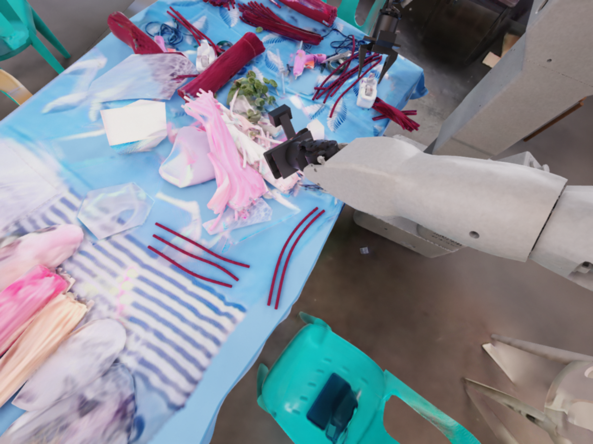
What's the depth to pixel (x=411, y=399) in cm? 80.8
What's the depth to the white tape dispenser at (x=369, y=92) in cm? 84.6
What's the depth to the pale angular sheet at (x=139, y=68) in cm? 79.5
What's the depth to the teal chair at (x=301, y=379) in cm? 93.8
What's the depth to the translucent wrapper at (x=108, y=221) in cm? 71.1
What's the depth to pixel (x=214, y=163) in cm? 69.3
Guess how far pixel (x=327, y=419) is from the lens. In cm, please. 90.2
